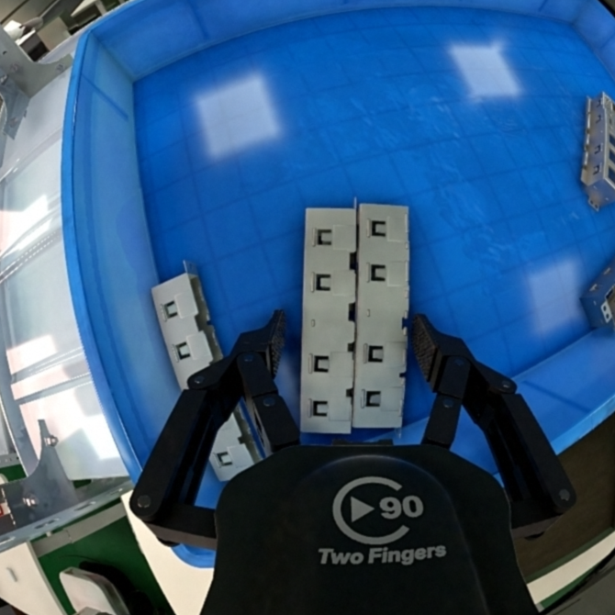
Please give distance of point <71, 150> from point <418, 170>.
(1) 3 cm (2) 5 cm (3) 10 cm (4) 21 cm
4
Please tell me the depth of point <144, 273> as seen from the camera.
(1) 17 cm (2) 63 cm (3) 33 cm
1
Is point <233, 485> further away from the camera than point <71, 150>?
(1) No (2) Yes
1
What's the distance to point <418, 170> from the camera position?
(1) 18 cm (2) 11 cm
1
